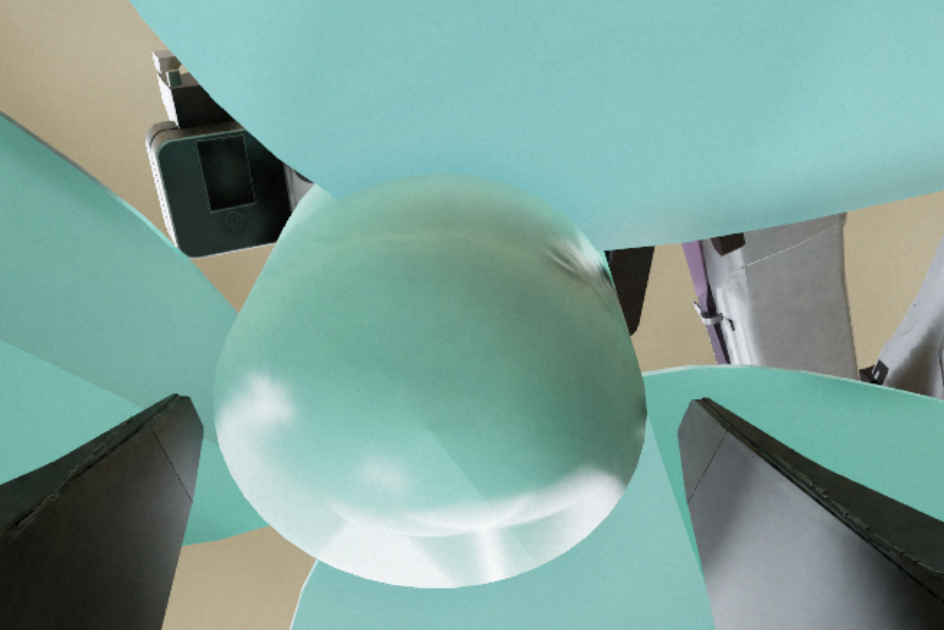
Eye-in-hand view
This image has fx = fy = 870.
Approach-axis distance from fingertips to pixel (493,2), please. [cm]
4.3cm in the pointing direction.
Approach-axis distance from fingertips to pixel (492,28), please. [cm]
4.2cm in the pointing direction.
